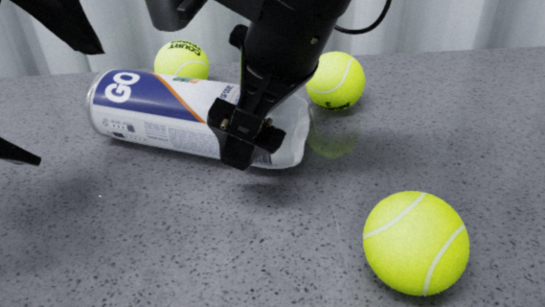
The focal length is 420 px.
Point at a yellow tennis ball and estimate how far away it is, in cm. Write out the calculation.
Location: (405, 245)
Endpoints: (363, 243), (469, 243)
Apparent size = 469 - 363 = 106 px
Physical size ≈ 6.4 cm
Depth = focal length · physical size / apparent size = 420 · 6.4 / 106 = 25.4 cm
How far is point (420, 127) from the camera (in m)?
0.454
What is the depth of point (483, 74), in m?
0.556
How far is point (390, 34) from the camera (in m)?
0.626
